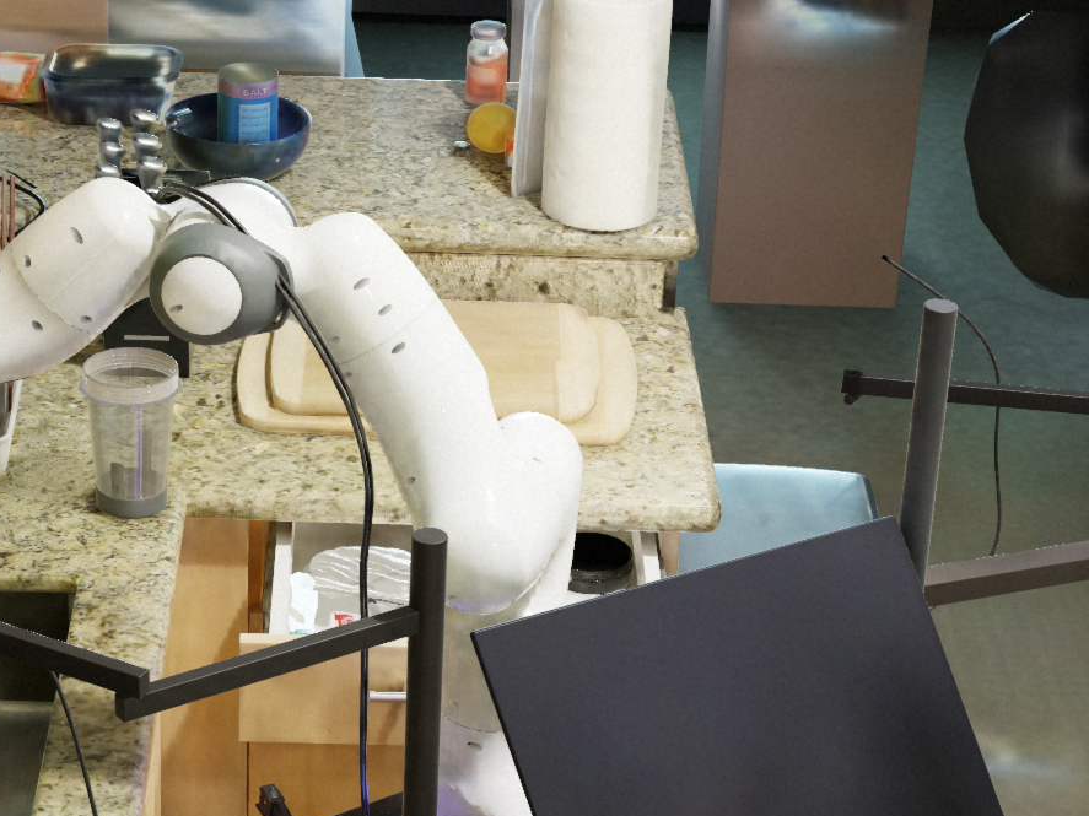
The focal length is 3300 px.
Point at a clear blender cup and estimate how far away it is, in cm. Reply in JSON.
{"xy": [129, 382], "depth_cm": 344.7}
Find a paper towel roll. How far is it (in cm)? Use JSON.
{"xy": [609, 153], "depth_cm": 382.7}
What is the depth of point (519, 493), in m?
2.80
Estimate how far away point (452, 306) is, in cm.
386.8
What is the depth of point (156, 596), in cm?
329.0
